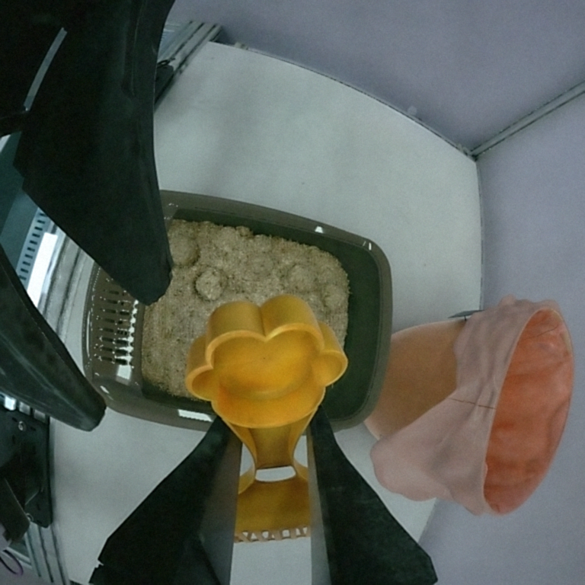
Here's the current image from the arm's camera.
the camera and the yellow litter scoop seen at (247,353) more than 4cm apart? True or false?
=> true
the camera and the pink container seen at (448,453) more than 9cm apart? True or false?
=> true
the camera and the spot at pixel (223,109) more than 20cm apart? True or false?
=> true
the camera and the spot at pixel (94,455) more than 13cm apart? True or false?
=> true
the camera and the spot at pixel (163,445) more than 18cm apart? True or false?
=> true
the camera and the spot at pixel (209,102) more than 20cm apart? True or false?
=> true
